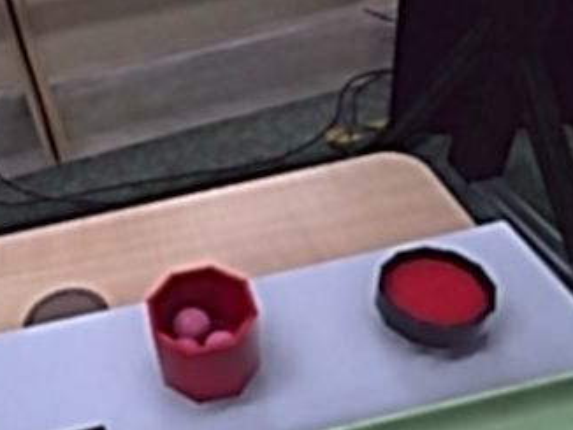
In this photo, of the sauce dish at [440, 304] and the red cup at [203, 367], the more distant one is the sauce dish.
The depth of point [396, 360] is 29.9 centimeters.
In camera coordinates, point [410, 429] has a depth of 26.4 centimeters.
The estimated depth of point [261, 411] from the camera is 27.6 centimeters.
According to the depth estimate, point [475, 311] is 30.3 centimeters from the camera.
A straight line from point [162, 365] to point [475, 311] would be 14.4 centimeters long.
